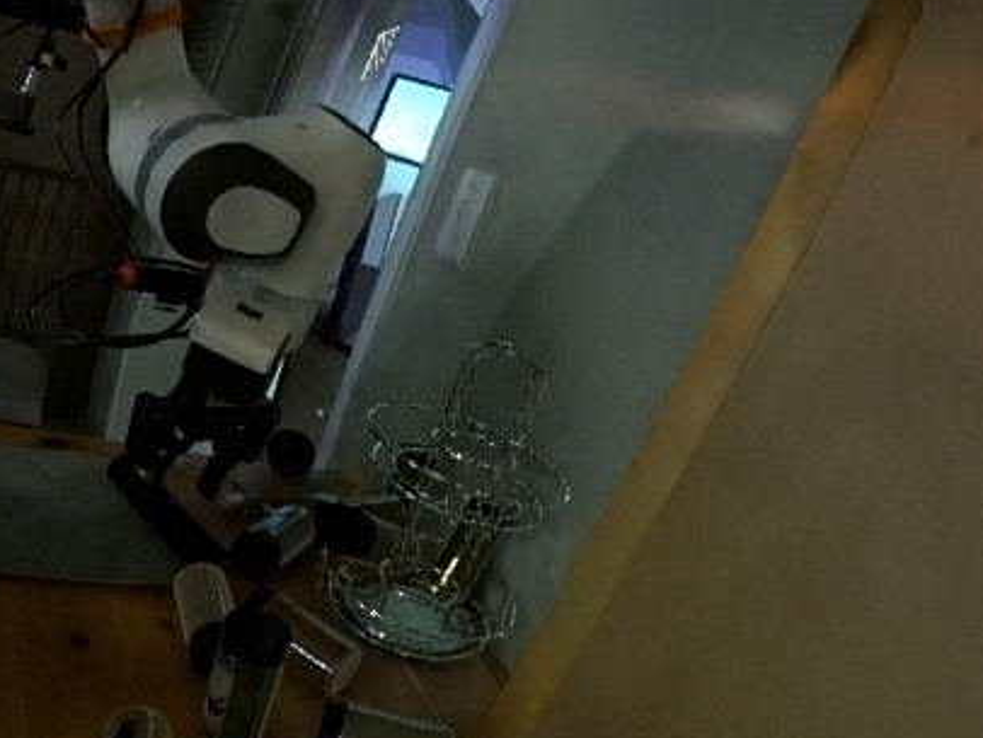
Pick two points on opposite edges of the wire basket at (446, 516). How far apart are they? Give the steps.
Real size ≈ 27.5 cm
Edge pixels: (398, 657), (506, 343)
Apparent size = √((506 - 398)² + (657 - 343)²) = 332 px
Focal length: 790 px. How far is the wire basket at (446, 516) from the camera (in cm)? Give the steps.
Distance = focal length × real size / apparent size = 790 × 27.5 / 332 = 65.4 cm
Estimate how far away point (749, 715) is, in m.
0.394
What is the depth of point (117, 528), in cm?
62.2
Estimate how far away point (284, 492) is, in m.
0.841
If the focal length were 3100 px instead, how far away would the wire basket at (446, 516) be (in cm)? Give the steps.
Distance = focal length × real size / apparent size = 3100 × 27.5 / 332 = 256.8 cm
